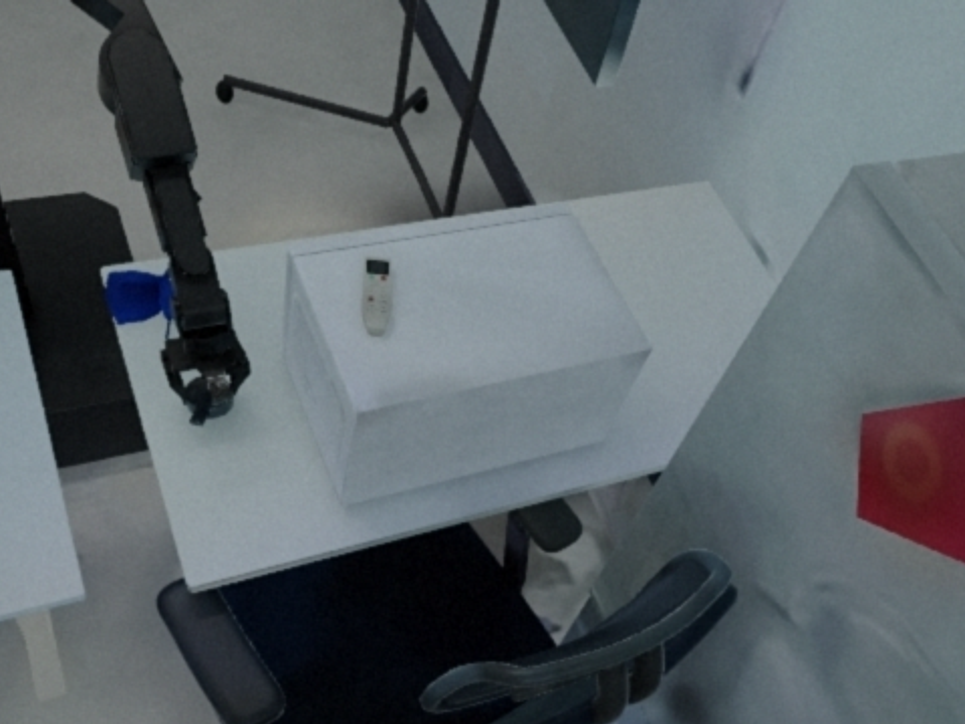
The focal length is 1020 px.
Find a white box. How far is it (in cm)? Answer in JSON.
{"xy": [559, 339], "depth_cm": 143.6}
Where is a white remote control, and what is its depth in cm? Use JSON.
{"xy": [379, 313], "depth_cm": 137.1}
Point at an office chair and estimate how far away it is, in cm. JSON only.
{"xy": [409, 660], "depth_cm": 166.8}
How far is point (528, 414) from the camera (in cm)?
148.7
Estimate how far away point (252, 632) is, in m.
1.643
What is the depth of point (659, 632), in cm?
100.4
